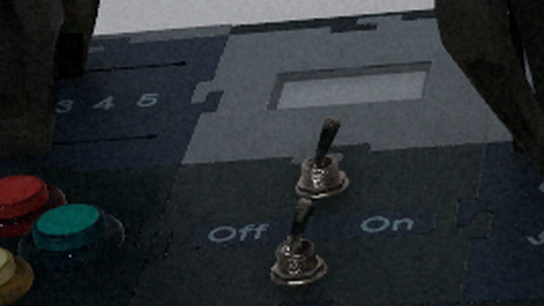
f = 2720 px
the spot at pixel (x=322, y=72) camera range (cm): 93
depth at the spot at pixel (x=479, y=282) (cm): 79
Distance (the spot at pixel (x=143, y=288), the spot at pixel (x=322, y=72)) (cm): 15
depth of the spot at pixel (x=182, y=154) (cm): 89
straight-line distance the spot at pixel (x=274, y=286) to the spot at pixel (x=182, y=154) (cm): 10
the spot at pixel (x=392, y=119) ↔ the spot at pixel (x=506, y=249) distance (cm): 10
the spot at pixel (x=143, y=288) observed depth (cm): 81
